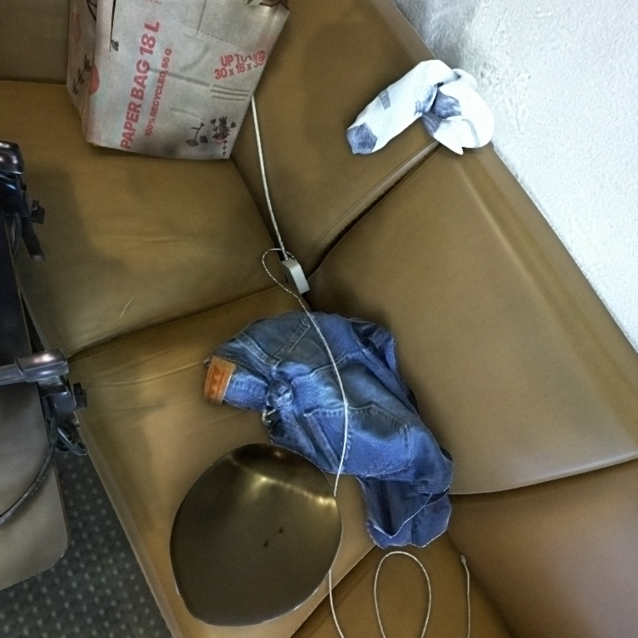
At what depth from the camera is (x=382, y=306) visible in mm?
765

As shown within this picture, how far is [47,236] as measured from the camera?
2.309 feet

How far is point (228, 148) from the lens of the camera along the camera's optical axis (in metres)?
0.919

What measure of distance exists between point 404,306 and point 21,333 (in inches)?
22.51

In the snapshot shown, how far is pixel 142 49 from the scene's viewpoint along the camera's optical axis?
0.655m

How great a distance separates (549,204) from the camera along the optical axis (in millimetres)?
692

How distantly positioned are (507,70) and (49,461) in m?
0.850

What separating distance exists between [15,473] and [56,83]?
0.876 m

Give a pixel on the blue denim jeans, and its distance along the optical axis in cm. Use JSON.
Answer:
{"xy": [395, 457], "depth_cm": 69.6}

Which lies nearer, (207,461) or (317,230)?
(207,461)

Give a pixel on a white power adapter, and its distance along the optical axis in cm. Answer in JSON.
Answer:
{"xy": [299, 279], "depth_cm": 93.2}

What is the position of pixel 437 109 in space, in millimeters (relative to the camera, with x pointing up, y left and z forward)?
(340, -192, 639)

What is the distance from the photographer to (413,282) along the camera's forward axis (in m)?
0.717

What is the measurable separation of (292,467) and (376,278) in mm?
374

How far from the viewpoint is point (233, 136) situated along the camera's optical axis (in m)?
0.898

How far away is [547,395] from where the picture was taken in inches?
25.29

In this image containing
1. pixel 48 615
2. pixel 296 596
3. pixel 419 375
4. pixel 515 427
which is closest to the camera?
pixel 296 596

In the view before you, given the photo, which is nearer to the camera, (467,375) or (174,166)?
(467,375)

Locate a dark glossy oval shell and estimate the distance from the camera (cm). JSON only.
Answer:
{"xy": [287, 540], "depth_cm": 60.7}

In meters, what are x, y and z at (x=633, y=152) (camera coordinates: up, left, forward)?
(0.246, -0.464, 0.583)
